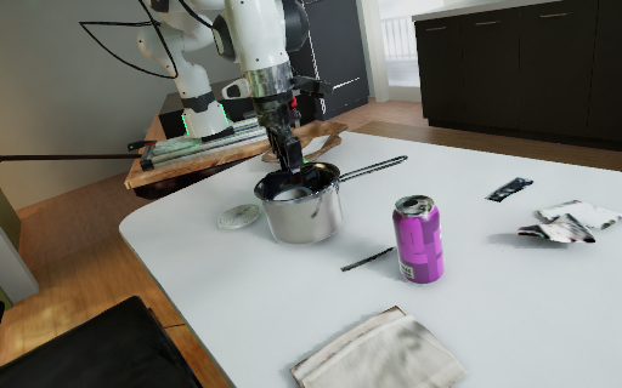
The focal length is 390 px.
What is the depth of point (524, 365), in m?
0.425
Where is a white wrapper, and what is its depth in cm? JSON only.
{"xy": [588, 216], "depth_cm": 61.9}
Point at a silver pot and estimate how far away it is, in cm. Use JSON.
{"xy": [300, 221], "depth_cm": 70.8}
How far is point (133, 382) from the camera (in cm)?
80.4
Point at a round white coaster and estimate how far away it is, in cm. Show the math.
Position in the image: (249, 211)
Opposite edges: (217, 223), (259, 209)
Apparent size = √((259 − 217)² + (223 − 209)²) = 44 px
Physical size ≈ 10.1 cm
Distance from the camera = focal length × physical size ÷ apparent size = 390 × 10.1 ÷ 44 = 89.5 cm
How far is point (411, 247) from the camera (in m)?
0.543
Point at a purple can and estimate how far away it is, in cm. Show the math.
Position in the image: (417, 268)
Opposite edges: (414, 195), (422, 283)
Apparent size = √((422 − 414)² + (283 − 195)²) = 88 px
Physical size ≈ 13.0 cm
Distance from the camera = focal length × physical size ÷ apparent size = 390 × 13.0 ÷ 88 = 57.6 cm
